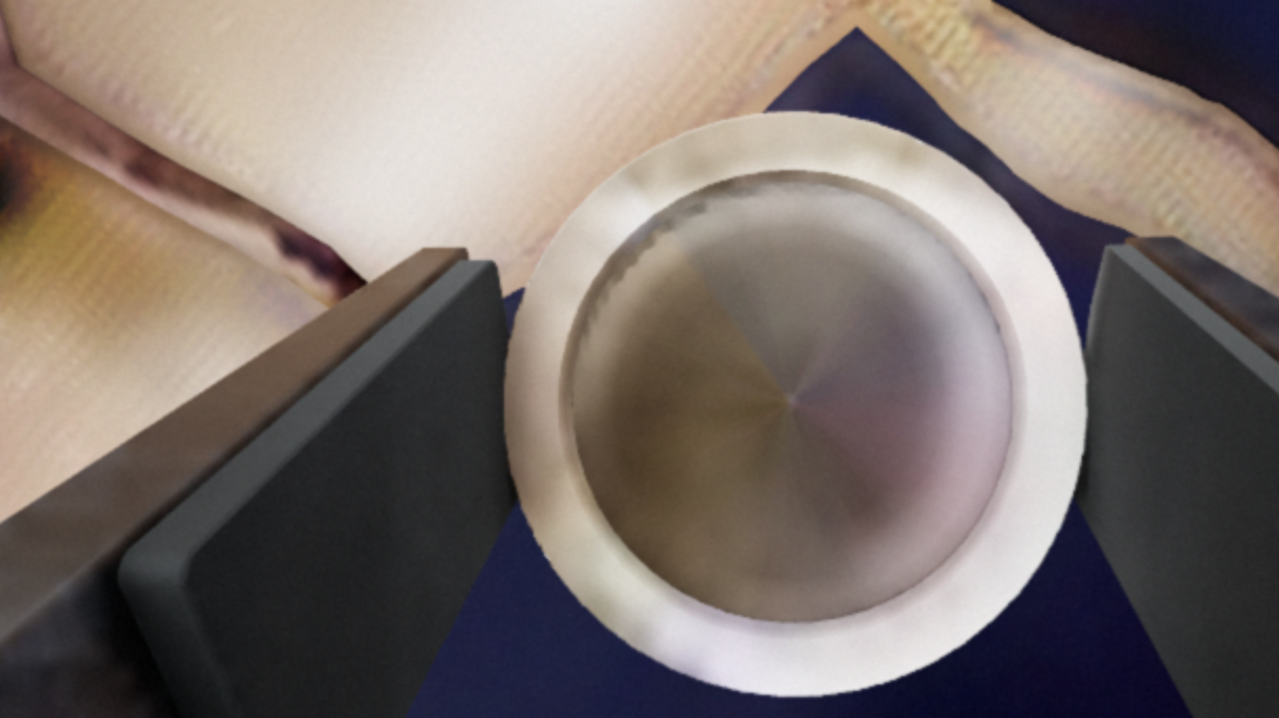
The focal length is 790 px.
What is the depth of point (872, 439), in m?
0.073
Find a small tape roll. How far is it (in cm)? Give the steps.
Position in the image: (784, 420)
Opposite edges: (795, 111), (795, 696)
Span in the image = 696 - 111 = 585 px
True span: about 5.2 cm
Depth = focal length * true span / span in the image = 790 * 5.2 / 585 = 7.0 cm
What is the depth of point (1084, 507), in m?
0.072
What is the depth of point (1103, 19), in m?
0.199
